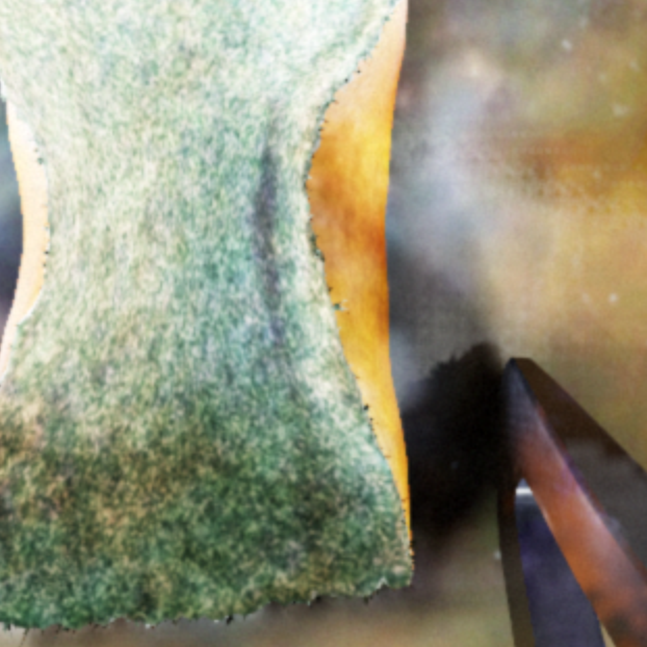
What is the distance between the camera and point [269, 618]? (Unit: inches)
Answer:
4.6 in
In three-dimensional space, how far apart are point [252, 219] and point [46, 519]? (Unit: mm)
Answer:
39 mm
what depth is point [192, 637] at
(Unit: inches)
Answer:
4.6 in
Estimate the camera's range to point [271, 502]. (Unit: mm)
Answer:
88 mm
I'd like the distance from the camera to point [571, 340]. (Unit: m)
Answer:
0.116 m
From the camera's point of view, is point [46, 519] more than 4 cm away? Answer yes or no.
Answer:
Yes
